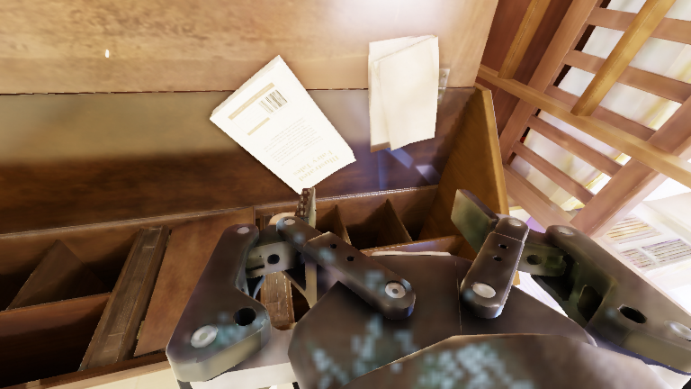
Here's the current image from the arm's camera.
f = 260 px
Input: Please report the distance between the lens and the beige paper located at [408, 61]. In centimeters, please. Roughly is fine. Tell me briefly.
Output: That's 39 centimeters.
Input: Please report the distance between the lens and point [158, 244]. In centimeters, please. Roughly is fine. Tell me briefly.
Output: That's 45 centimeters.
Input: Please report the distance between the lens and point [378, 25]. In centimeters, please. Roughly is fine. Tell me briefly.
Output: That's 37 centimeters.
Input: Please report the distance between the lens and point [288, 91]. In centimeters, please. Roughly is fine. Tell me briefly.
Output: That's 36 centimeters.
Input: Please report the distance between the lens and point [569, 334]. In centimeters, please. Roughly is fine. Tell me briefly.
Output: That's 7 centimeters.
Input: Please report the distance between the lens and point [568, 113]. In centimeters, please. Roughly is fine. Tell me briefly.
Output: That's 71 centimeters.
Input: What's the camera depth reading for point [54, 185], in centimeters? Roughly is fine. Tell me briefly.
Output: I'd say 39 centimeters.
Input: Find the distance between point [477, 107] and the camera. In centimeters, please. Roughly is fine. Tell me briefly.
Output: Estimated at 47 centimeters.
